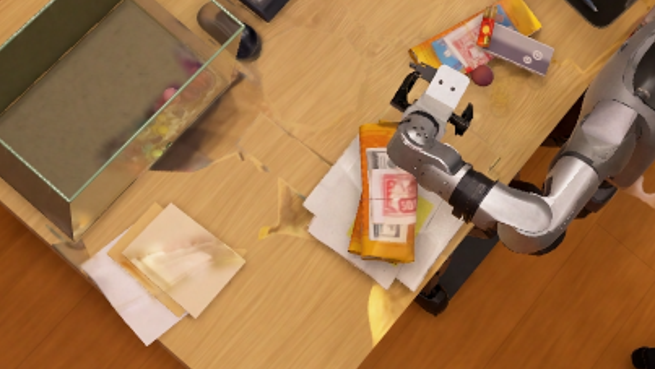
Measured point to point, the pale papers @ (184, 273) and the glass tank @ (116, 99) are 0.29 metres apart.
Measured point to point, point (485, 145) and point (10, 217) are 1.13 metres apart.
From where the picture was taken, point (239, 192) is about 1.80 metres away.
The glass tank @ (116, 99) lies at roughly 1.79 metres from the camera.
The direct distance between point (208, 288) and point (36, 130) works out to 0.35 metres.
